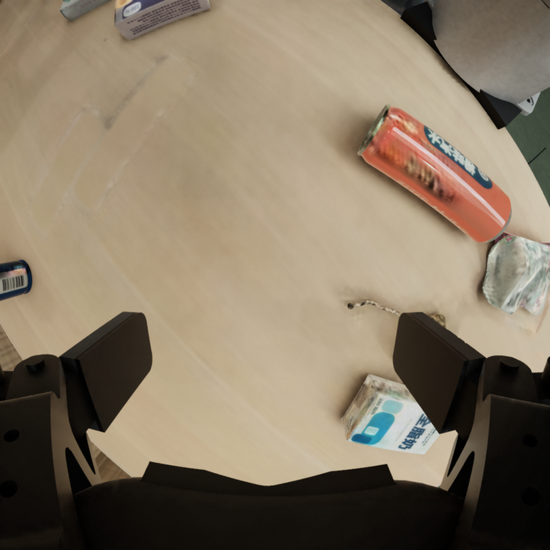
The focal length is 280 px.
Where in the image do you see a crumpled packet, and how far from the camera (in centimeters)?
[512, 264], 20.9 centimeters

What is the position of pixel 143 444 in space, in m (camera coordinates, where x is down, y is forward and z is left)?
(0.228, 0.297, 0.177)

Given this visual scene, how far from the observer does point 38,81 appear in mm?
226

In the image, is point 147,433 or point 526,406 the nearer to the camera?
point 526,406

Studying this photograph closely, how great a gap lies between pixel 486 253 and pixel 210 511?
32.0 centimetres

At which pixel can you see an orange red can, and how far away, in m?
(440, 164), 0.175 m

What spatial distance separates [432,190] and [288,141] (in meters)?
0.133

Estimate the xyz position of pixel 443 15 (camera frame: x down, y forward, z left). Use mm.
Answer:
(-274, 162, -178)

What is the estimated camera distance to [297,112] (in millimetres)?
227

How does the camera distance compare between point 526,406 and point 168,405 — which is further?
point 168,405

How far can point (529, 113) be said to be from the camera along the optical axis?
0.187 meters

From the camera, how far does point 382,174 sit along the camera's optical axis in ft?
0.760

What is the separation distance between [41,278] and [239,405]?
0.295m

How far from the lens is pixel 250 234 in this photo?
247 mm

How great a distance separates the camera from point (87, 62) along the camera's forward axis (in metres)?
0.222

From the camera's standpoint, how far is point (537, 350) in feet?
0.814

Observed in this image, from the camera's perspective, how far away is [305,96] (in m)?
0.224

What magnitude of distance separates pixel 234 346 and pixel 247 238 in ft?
0.345

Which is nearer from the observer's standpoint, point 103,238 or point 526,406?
point 526,406
